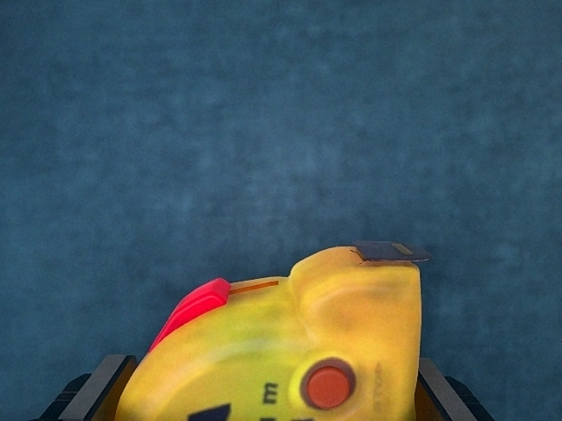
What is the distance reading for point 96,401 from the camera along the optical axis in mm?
116

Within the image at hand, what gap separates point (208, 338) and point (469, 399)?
6.3 centimetres

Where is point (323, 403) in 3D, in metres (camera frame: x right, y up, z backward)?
(0.009, -0.039, -0.112)

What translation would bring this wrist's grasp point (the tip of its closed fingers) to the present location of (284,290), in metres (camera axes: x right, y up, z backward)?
(0.004, 0.030, 0.023)

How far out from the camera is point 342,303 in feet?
0.37

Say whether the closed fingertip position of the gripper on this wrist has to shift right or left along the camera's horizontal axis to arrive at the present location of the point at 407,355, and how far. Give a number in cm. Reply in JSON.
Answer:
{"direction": "right", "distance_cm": 2.9}

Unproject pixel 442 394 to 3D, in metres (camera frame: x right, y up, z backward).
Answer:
(0.036, -0.041, -0.122)

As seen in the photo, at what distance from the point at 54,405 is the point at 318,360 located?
0.197 feet

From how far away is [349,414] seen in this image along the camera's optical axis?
0.11 metres

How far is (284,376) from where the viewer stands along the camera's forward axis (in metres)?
0.11

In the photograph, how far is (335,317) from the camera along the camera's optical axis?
11.2 centimetres

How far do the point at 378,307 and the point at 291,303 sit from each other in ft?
0.06

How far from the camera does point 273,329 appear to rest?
0.370 feet

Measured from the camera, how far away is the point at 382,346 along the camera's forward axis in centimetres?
11.3

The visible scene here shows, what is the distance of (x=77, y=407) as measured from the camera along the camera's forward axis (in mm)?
113

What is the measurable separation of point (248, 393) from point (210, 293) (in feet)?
0.07

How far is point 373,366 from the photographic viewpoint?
11.3cm

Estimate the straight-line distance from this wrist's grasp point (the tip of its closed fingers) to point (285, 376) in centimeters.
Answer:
3.8

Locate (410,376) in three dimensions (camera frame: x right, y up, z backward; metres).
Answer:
(0.027, -0.035, -0.115)
